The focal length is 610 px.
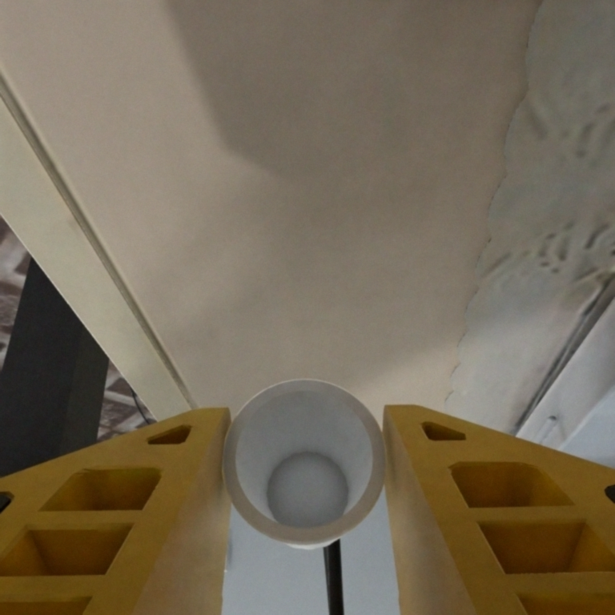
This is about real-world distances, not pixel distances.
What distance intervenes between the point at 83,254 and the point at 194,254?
0.023 meters

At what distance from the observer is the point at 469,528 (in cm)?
6.1

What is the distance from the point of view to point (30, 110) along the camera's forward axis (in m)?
0.095

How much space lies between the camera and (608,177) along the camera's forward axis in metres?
0.112

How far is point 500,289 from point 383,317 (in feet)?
0.093

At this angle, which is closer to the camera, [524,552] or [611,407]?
[524,552]

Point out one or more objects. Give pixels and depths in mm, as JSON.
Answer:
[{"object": "white hollow cylinder", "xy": [330, 456], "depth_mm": 119}]

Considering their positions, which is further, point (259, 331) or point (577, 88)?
point (259, 331)

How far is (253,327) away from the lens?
0.152m

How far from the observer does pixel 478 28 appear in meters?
0.087

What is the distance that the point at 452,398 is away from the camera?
189mm

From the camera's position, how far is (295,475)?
0.387 feet

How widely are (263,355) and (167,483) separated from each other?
93 millimetres

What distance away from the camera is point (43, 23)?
0.084 metres

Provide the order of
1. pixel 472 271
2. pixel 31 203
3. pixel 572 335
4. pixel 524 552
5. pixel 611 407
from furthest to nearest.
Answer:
pixel 611 407 → pixel 572 335 → pixel 472 271 → pixel 31 203 → pixel 524 552

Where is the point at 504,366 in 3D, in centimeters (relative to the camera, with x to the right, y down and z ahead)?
(5.5, 1.7, 17.3)

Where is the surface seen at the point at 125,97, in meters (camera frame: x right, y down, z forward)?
(-0.028, -0.032, 0.094)

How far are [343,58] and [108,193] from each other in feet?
0.161
